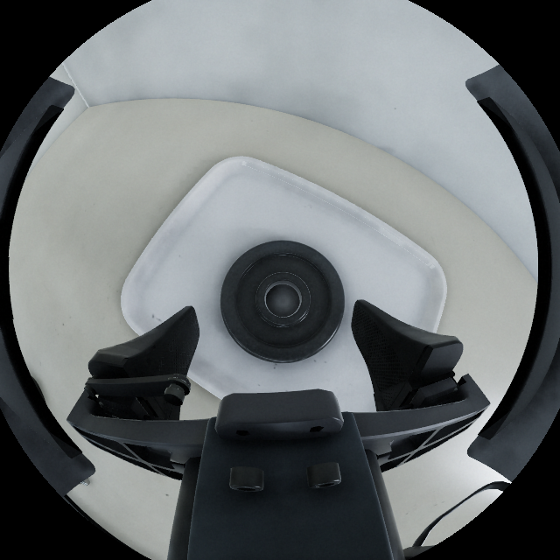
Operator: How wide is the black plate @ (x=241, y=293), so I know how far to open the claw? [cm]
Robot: approximately 9.0 cm
